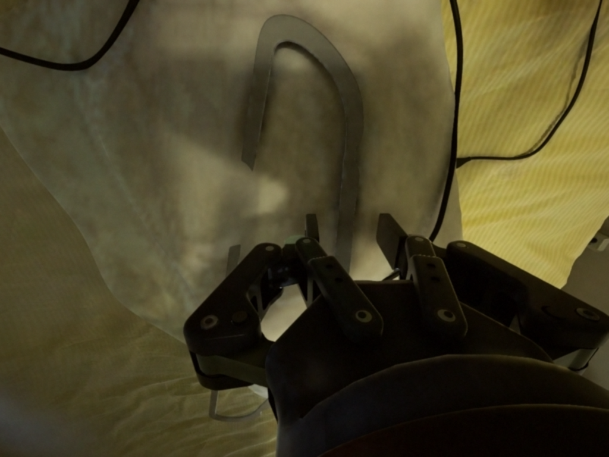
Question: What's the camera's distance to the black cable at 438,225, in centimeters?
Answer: about 19.2 centimeters

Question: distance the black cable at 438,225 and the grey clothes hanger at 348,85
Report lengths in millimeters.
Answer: about 123 millimeters

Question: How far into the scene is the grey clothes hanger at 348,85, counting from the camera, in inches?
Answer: about 5.3 inches

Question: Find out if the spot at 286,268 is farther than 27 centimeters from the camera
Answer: no

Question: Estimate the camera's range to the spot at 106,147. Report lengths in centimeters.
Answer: about 17.4 centimeters

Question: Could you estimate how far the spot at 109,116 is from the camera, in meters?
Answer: about 0.165 meters

